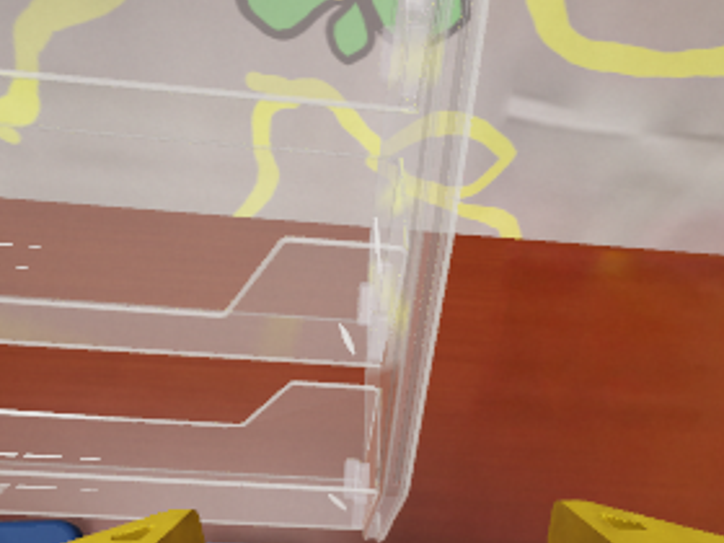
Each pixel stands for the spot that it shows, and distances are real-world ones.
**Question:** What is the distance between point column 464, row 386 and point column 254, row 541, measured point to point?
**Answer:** About 12.3 centimetres.

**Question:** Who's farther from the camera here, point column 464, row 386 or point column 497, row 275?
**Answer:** Point column 497, row 275.

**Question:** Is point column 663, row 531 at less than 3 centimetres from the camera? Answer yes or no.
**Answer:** No.

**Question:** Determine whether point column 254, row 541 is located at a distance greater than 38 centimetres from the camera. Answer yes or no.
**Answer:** No.

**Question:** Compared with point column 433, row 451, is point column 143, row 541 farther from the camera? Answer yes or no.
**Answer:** No.

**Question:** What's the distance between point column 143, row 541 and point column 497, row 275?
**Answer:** About 24.7 centimetres.

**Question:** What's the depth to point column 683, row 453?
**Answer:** About 21.2 centimetres.

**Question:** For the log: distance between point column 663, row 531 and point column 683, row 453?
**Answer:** About 18.8 centimetres.

